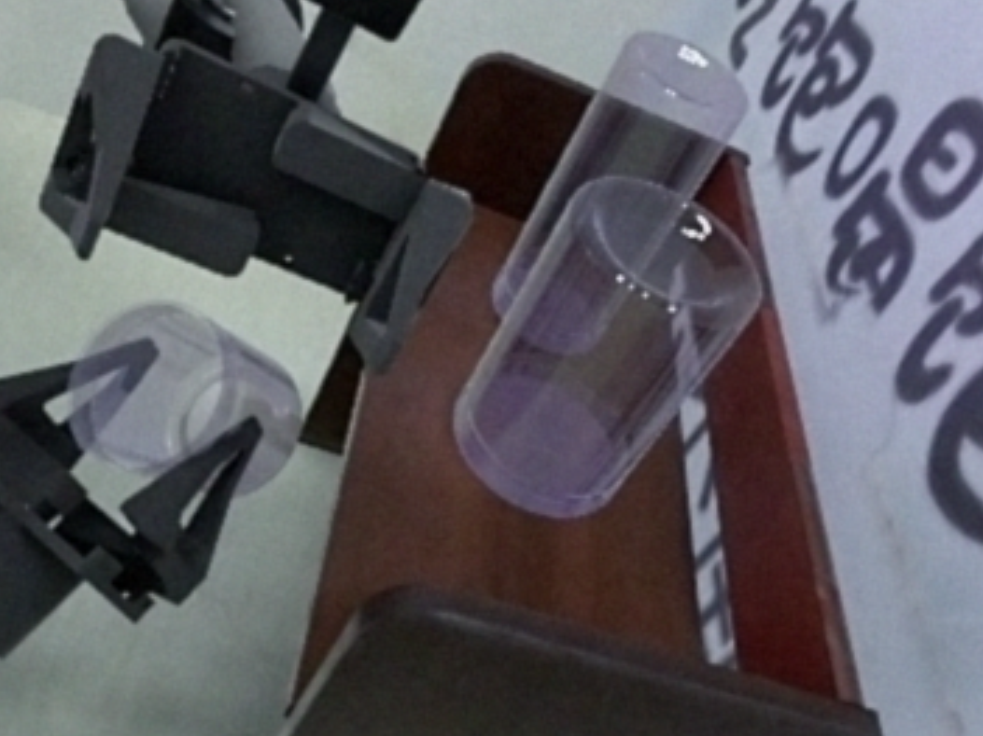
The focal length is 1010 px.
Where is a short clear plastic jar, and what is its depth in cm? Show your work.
Location: (158, 418)
Edges: (80, 352), (290, 458)
Size in pixels = √((290 − 80)² + (458 − 352)²) = 235 px
Physical size ≈ 11.1 cm
Distance = focal length × physical size / size in pixels = 1010 × 11.1 / 235 = 47.7 cm
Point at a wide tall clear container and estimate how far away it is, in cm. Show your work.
Location: (572, 376)
Edges: (490, 486), (699, 207)
Size in pixels = √((699 − 490)² + (486 − 207)²) = 349 px
Physical size ≈ 16.8 cm
Distance = focal length × physical size / size in pixels = 1010 × 16.8 / 349 = 48.6 cm
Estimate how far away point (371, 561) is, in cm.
44.6
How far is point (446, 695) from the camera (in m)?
0.35
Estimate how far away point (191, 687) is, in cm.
66.3
